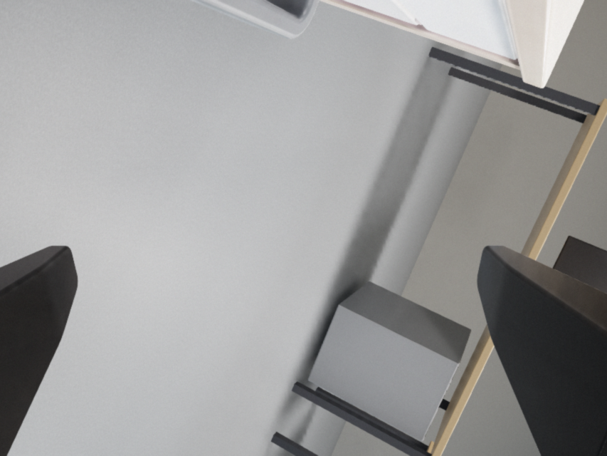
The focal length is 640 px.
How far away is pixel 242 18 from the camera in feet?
0.645

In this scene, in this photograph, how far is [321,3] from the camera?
1486 mm

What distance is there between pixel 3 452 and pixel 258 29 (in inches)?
48.32

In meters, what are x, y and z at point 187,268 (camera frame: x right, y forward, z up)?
(-0.259, 1.428, -0.090)

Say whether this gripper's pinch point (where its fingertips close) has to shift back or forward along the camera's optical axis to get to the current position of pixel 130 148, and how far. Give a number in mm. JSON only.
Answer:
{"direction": "forward", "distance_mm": 894}

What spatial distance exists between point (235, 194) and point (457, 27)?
49.36 inches

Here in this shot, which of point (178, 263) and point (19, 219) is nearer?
point (19, 219)

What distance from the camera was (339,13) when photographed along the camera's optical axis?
1615 millimetres

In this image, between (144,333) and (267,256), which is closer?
(144,333)

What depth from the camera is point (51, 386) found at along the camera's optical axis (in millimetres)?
1115

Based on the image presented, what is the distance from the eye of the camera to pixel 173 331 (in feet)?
4.938

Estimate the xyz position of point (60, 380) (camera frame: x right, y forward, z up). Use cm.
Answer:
(-43.2, 113.3, -27.1)

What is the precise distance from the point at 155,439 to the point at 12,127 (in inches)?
45.17

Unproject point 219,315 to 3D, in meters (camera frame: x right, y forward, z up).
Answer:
(-0.230, 1.752, -0.240)

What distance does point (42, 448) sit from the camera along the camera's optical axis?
1176 mm

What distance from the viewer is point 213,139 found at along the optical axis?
50.36 inches

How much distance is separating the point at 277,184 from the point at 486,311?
1.612 m

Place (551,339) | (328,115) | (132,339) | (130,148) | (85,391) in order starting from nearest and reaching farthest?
(551,339) → (130,148) → (85,391) → (132,339) → (328,115)

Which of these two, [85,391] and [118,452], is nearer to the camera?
[85,391]

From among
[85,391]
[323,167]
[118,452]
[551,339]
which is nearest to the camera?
[551,339]

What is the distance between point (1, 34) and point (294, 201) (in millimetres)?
1271

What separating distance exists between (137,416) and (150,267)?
462mm

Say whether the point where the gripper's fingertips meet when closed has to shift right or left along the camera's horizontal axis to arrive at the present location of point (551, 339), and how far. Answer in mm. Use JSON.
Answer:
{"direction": "right", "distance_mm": 46}

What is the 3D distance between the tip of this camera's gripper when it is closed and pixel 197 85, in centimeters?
105.0

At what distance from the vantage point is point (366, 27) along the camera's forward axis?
1861mm

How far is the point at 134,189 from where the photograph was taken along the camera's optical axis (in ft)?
3.586

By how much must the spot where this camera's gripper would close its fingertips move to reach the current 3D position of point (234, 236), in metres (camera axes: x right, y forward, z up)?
(-0.168, 1.470, -0.016)
